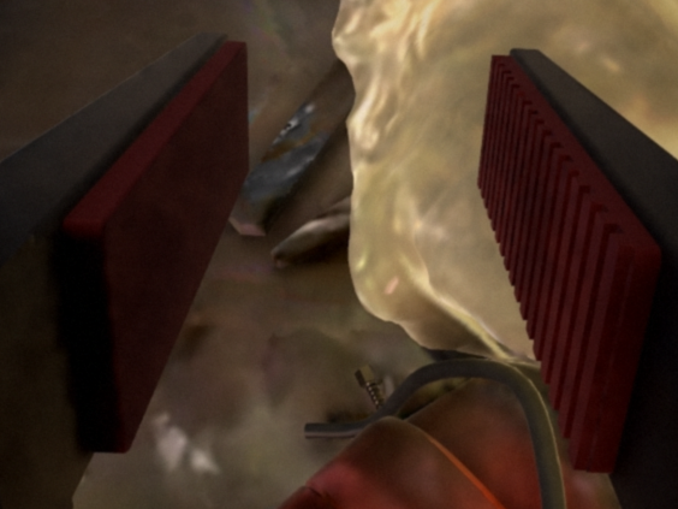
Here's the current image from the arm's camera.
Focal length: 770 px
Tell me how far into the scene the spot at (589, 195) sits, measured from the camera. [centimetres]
The depth is 6.5 cm.
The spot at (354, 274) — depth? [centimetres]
20.9 cm, roughly.
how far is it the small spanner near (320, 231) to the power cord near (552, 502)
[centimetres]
Looks like 15.9 cm.
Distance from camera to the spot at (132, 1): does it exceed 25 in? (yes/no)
no
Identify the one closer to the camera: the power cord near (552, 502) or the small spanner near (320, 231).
The power cord is closest.
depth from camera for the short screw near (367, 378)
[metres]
I'd estimate 0.264 m.
